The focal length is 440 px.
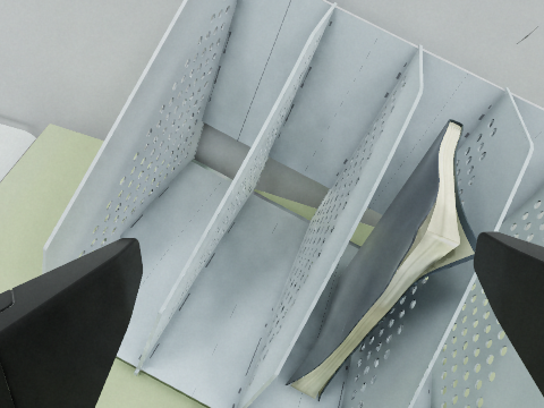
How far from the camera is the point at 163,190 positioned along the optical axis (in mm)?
473

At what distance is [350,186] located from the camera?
1.200ft

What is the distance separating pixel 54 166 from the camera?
0.453 meters

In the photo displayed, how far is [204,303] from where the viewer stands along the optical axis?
0.394 metres

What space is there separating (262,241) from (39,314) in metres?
0.403

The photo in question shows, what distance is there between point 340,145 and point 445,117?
102mm

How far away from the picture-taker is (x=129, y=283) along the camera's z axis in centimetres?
10.2

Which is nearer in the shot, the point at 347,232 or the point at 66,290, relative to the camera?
the point at 66,290

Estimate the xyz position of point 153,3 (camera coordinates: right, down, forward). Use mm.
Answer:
(-113, -190, 413)

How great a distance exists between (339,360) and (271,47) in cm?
28.3

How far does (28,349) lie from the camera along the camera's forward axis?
6.7 cm

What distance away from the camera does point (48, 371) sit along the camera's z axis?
72 mm

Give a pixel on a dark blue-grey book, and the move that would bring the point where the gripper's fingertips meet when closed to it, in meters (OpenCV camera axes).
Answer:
(381, 275), offset (0.063, 0.034, 0.175)

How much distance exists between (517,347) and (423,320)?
23.4cm

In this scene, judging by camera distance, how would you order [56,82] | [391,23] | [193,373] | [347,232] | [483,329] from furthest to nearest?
[56,82], [391,23], [483,329], [193,373], [347,232]

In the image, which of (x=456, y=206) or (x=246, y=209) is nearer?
(x=456, y=206)

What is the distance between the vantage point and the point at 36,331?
0.226 feet

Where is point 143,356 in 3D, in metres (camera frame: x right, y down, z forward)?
(-0.094, 0.112, 0.318)
